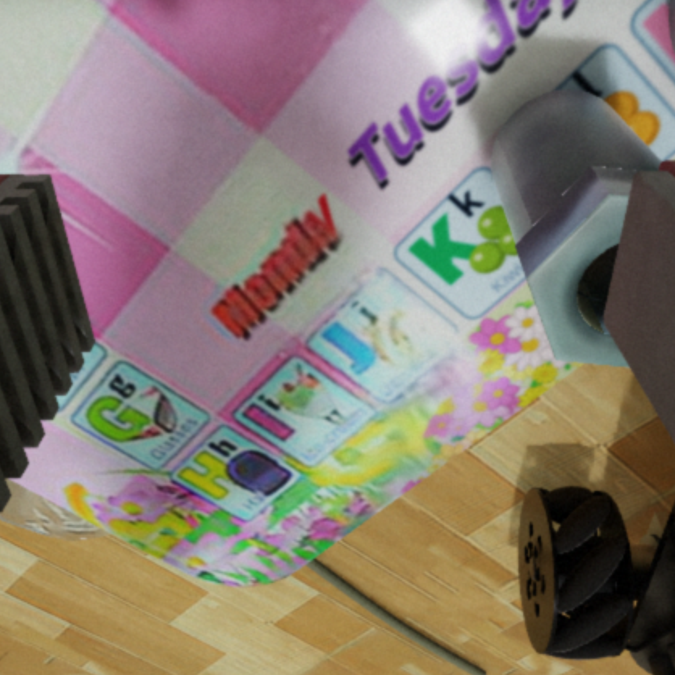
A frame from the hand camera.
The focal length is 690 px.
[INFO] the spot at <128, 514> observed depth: 25.1 centimetres
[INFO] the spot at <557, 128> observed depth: 14.0 centimetres
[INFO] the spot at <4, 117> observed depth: 17.1 centimetres
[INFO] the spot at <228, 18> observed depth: 15.5 centimetres
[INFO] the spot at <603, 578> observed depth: 55.1 centimetres
